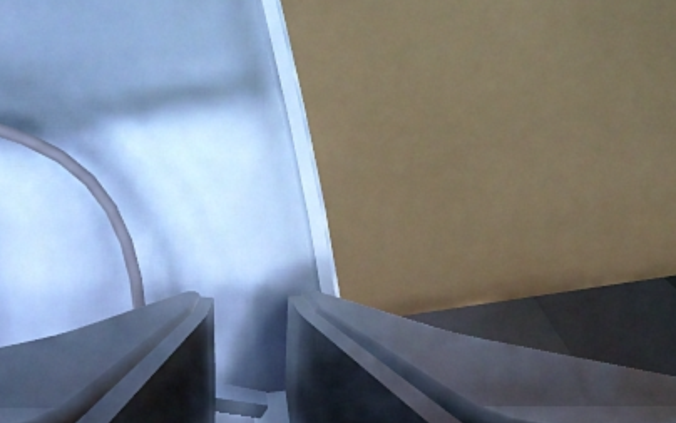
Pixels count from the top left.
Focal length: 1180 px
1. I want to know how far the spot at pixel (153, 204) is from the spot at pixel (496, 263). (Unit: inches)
7.8in
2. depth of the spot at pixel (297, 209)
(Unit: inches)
3.9in
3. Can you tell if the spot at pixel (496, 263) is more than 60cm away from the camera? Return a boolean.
false
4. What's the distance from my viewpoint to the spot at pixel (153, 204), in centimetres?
10.5cm
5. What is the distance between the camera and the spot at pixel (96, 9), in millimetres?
103mm
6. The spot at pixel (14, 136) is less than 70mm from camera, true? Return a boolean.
false
